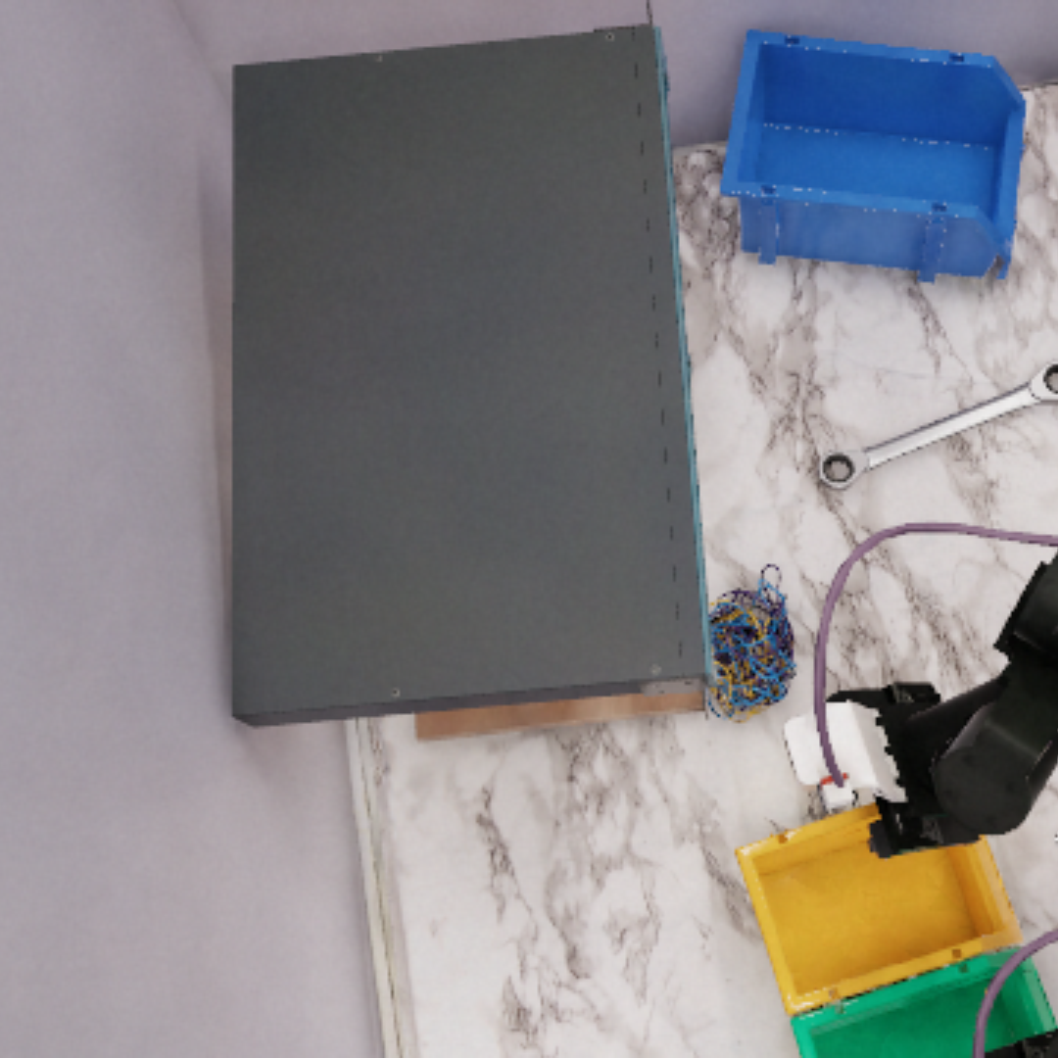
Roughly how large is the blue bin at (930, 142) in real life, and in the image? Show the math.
Actual size ≈ 24.6 cm
Opposite edges: (729, 143), (1019, 175)
Apparent size = sqrt((1019 - 729)^2 + (175 - 143)^2) = 292 px
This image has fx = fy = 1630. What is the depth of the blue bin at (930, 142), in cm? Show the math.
Depth = focal length * actual size / apparent size = 1630 * 24.6 / 292 = 137.3 cm
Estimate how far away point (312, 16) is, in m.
1.23
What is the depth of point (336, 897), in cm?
115.5
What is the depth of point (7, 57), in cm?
80.2
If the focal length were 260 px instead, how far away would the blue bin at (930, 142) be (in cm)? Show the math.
Depth = focal length * actual size / apparent size = 260 * 24.6 / 292 = 21.9 cm
